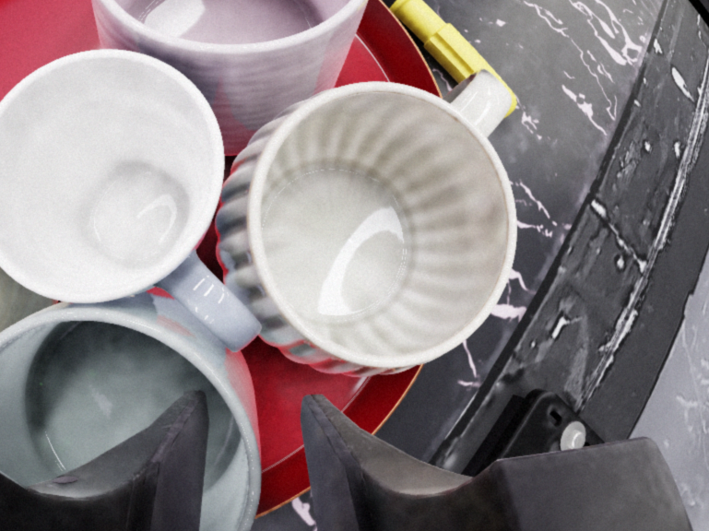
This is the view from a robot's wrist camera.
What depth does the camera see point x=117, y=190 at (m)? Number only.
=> 0.185
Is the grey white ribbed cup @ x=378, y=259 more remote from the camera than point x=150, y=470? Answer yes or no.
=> Yes
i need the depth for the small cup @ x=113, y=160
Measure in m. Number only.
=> 0.179
